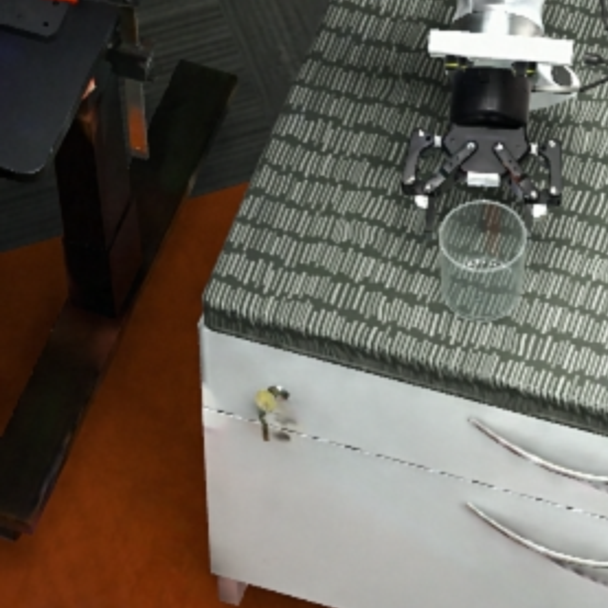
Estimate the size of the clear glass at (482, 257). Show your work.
Actual size ≈ 11.5 cm
Opposite edges: (482, 199), (482, 322)
Size in pixels = 322 - 199 = 123 px
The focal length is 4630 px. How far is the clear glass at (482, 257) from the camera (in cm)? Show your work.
Distance = focal length × actual size / size in pixels = 4630 × 11.5 / 123 = 432.9 cm
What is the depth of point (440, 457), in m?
4.435
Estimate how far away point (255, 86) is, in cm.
518.5
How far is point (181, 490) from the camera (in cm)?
488.4
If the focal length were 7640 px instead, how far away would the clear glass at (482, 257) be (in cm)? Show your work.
Distance = focal length × actual size / size in pixels = 7640 × 11.5 / 123 = 714.3 cm
